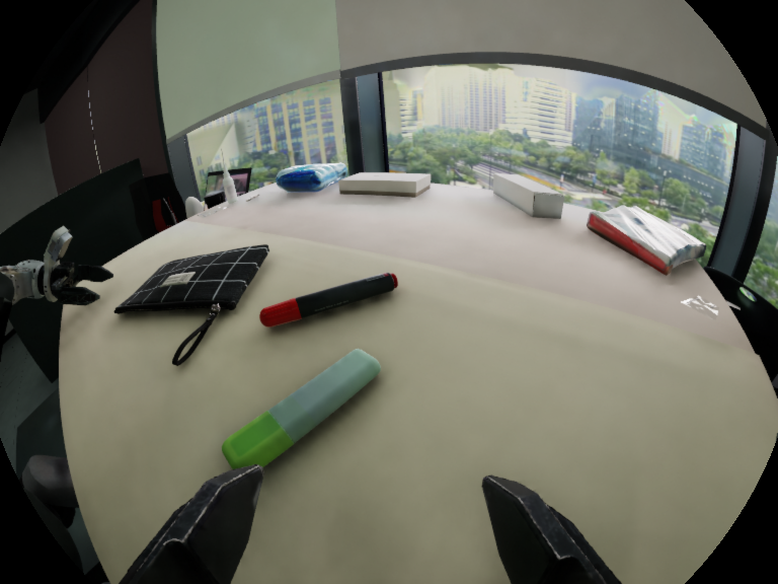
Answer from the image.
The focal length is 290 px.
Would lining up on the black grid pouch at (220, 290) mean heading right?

nope

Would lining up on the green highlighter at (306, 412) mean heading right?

nope

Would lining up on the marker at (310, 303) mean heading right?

nope

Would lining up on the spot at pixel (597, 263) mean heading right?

yep

